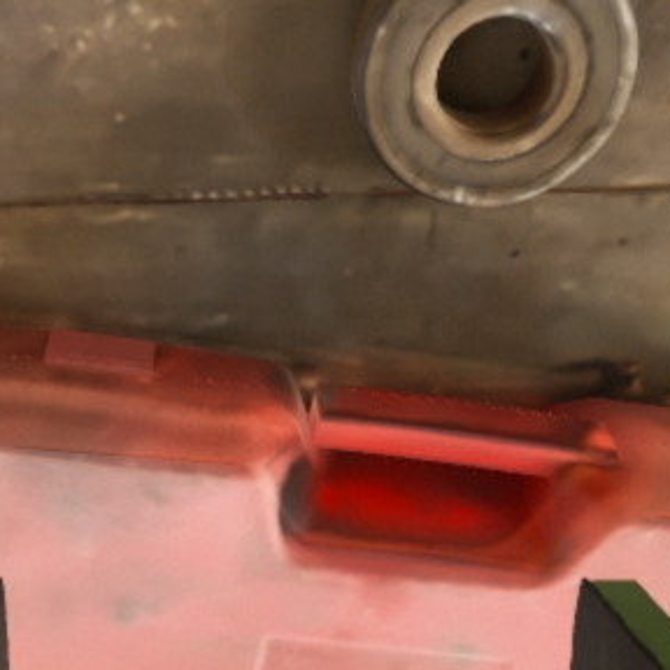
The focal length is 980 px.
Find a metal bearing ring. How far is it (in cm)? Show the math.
Pixel: (575, 91)
Edge pixels: (356, 103), (625, 103)
Span in the image = 625 - 356 = 269 px
Physical span ≈ 10.9 cm
Depth = focal length × physical span / span in the image = 980 × 10.9 / 269 = 39.7 cm
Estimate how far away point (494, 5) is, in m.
0.37
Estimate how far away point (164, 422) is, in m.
0.42
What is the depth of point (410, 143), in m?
0.40
